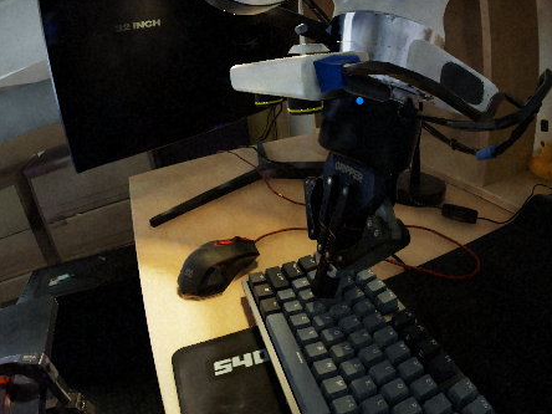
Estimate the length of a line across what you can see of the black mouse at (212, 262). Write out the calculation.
Actual span ≈ 5.8 cm
Opposite edges: (198, 247), (231, 282)
Apparent span = √((231 − 198)² + (282 − 247)²) = 48 px
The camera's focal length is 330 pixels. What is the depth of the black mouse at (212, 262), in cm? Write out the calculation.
Distance = focal length × actual span ÷ apparent span = 330 × 5.8 ÷ 48 = 39.9 cm
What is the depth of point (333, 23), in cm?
20.1
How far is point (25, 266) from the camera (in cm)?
161.5
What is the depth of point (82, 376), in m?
1.120
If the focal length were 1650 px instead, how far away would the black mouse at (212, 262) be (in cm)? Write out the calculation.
Distance = focal length × actual span ÷ apparent span = 1650 × 5.8 ÷ 48 = 199.4 cm
